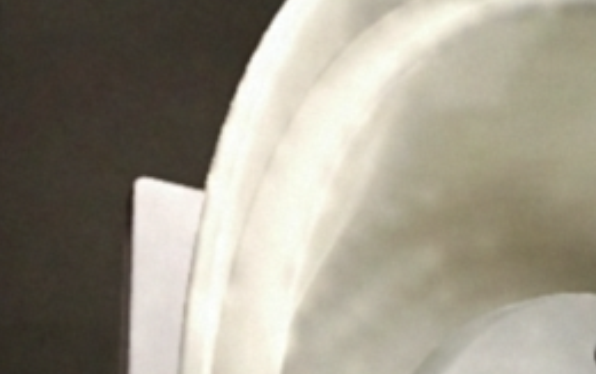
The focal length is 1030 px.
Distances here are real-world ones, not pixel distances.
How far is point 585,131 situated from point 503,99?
2.2cm

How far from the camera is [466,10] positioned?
0.133 metres

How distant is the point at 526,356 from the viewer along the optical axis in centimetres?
14.8

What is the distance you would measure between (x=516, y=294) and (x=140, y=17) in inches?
4.06

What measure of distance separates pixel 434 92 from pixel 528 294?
4.6cm

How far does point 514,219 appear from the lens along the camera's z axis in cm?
16.9

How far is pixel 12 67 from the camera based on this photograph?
19.4 cm

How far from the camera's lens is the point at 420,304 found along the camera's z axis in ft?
0.500

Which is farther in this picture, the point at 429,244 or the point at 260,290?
the point at 429,244

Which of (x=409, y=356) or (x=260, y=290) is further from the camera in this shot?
(x=409, y=356)

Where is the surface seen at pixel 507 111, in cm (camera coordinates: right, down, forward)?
(3.0, -1.1, 15.6)

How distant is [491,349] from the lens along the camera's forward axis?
14.6 cm

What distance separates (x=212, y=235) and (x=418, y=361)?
0.080 metres

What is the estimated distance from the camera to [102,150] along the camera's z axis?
0.190 metres

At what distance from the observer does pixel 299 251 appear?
9.3cm

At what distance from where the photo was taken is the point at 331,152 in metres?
0.103

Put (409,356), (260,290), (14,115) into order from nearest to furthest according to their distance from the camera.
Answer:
1. (260,290)
2. (409,356)
3. (14,115)

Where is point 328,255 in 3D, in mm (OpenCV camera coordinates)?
(4, 9, 133)

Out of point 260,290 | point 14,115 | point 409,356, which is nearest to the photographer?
point 260,290

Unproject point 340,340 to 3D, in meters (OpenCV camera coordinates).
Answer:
(0.006, 0.021, 0.138)

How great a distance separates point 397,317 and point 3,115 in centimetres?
8.4

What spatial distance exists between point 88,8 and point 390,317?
105mm
